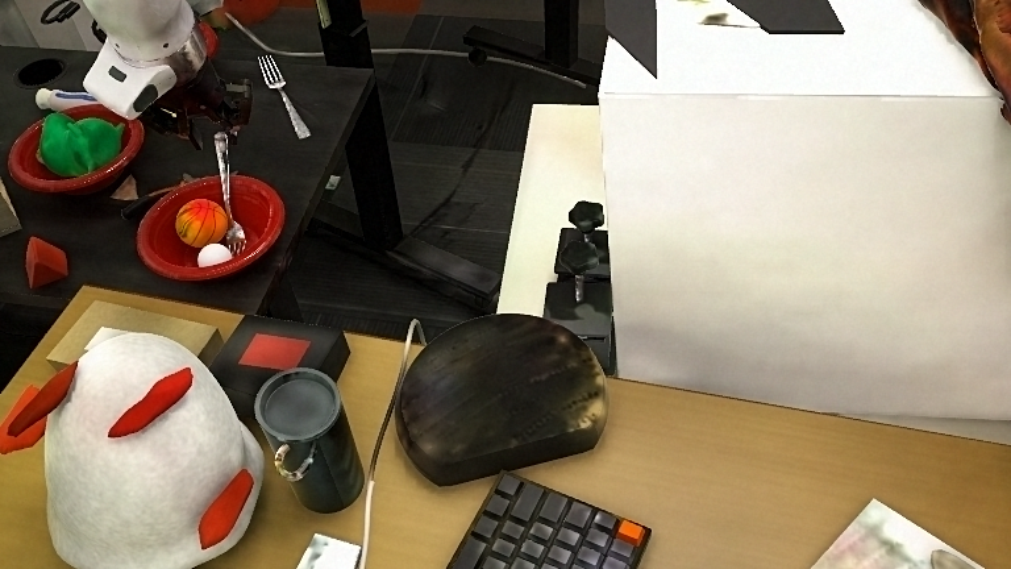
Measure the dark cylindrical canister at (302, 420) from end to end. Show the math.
True size ≈ 14.5 cm
Edge pixels: (286, 370), (333, 512)
Size in pixels = sqrt((333 - 286)^2 + (512 - 370)^2) = 150 px
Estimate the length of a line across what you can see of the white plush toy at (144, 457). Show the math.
True size ≈ 19.7 cm
Edge pixels: (47, 513), (232, 407)
Size in pixels = sqrt((232 - 47)^2 + (513 - 407)^2) = 213 px
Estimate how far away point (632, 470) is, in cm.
90.9
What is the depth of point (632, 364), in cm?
105.6
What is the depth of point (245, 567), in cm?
86.8
